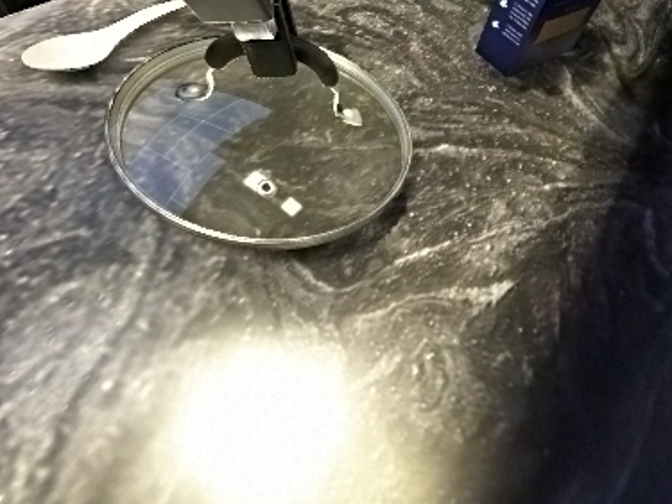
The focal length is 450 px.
Looking at this photo, is the white spoon located at (72, 51) farther from the camera than the clear pot lid located at (341, 155)?
=> Yes.
Looking at this photo, is the spot at pixel (223, 54) farther from the camera than the spot at pixel (400, 198)?
=> No.
Looking at this photo, is the spot at pixel (321, 31) farther from the camera than the spot at pixel (104, 463)?
=> Yes.
Depth to the spot at pixel (9, 348), please.
=> The photo places the spot at pixel (9, 348) at a depth of 23.9 centimeters.
Camera-to-spot at pixel (292, 27) range?
=> Judging by eye, the spot at pixel (292, 27) is 22.7 centimeters from the camera.
If I drew a straight line from the spot at pixel (9, 348) to the white spoon located at (72, 51), how long would it be?
=> The estimated distance from the white spoon located at (72, 51) to the spot at pixel (9, 348) is 20.1 centimeters.
